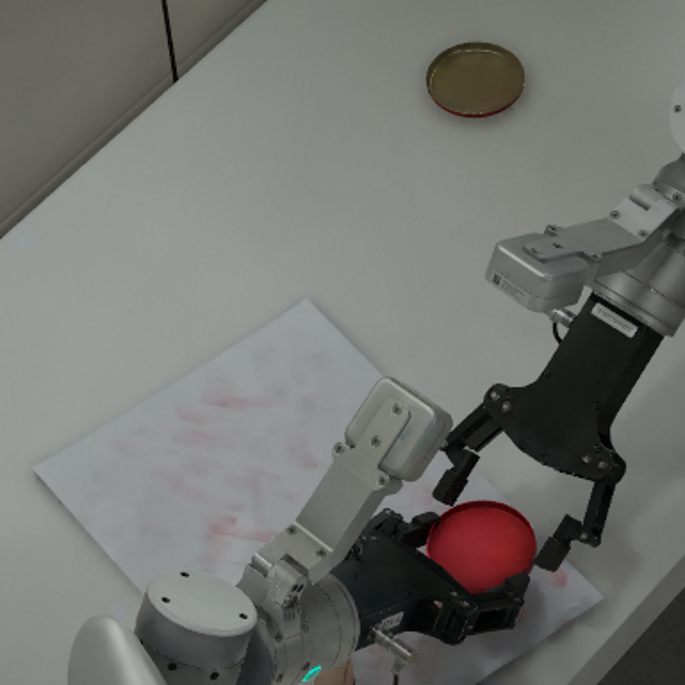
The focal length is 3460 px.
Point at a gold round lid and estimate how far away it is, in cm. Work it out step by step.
Pixel: (477, 91)
Endpoints: (426, 79), (524, 79)
Size in pixels = 524 - 426 = 98 px
True size: about 6.5 cm
Distance from the camera = focal length * true size / size in pixels = 3460 * 6.5 / 98 = 229.5 cm
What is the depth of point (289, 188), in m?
2.264
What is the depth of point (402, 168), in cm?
227.1
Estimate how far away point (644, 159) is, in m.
2.268
